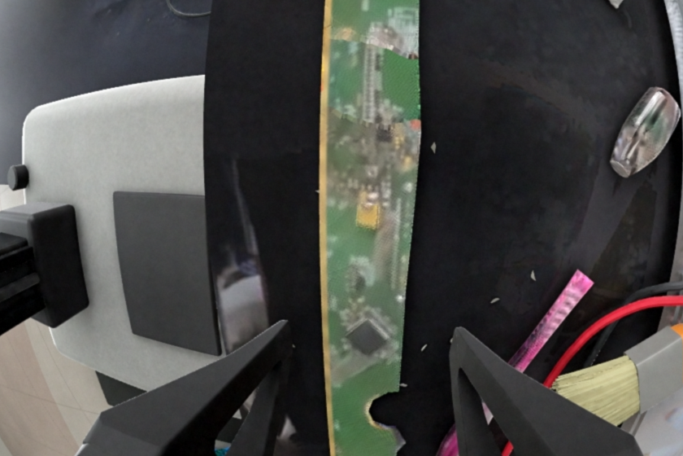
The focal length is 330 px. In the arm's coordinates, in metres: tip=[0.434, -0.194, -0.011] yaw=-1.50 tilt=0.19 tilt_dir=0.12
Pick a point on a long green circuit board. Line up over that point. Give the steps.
Long green circuit board: at (378, 103)
Where the gripper would land: (372, 327)
Offset right in the image ≈ 0.000 m
Offset up in the image ≈ 0.081 m
Image right, in the arm's axes = (cos(yaw), sin(yaw)) = (cos(-1.50), sin(-1.50)) = (0.071, -0.997)
Image up, in the arm's axes = (-sin(yaw), cos(yaw)) = (0.997, 0.071)
Move = offset right × image right + offset up × image up = 0.000 × (0.071, -0.997) + 0.081 × (0.997, 0.071) = (0.081, 0.006) m
New position = tip + move = (0.434, -0.194) + (0.081, 0.006) = (0.515, -0.188) m
Length of the move = √(0.081² + 0.006²) = 0.081 m
Lined up before moving (within 0.02 m)? 0.081 ≥ 0.02, so no
